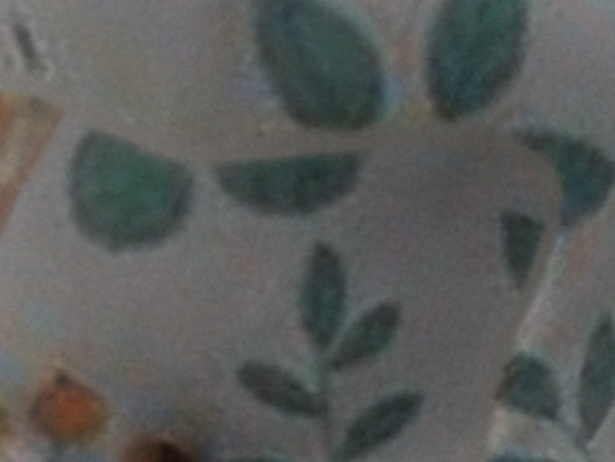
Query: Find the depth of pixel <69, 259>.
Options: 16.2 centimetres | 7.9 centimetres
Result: 16.2 centimetres
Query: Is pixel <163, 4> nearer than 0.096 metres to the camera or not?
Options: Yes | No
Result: No
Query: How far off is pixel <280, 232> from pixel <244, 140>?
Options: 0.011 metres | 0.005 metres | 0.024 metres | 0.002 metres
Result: 0.024 metres
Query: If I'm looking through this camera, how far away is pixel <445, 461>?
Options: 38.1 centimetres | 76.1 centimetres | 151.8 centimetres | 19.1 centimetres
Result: 19.1 centimetres
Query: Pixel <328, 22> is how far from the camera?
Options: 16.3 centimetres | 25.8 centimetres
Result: 16.3 centimetres
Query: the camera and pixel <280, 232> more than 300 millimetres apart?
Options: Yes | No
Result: No
